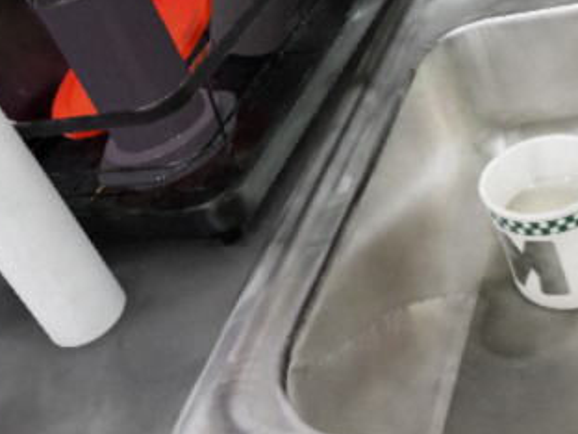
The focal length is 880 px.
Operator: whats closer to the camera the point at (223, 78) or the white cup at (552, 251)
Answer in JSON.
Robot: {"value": "white cup at (552, 251)"}
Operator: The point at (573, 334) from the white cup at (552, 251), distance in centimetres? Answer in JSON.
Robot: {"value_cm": 5.7}
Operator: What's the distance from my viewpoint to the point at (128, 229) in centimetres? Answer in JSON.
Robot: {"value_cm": 55.7}
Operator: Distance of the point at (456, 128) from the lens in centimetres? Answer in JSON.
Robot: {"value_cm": 69.9}
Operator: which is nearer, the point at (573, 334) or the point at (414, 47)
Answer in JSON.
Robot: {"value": "point at (573, 334)"}
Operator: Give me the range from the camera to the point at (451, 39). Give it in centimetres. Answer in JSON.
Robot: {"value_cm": 66.1}
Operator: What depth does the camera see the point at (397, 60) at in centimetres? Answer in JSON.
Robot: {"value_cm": 65.4}
